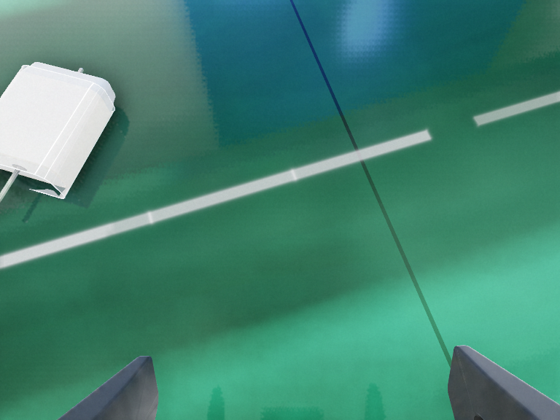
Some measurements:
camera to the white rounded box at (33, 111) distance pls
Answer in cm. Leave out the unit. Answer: 18.6
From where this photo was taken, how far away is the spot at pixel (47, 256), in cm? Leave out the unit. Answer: 18.1
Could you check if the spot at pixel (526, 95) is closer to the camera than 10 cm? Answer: No.
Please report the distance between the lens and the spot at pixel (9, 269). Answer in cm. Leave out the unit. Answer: 17.9
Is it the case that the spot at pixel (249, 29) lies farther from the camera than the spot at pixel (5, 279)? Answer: Yes.
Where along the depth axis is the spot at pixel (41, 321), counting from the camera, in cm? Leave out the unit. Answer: 17.0
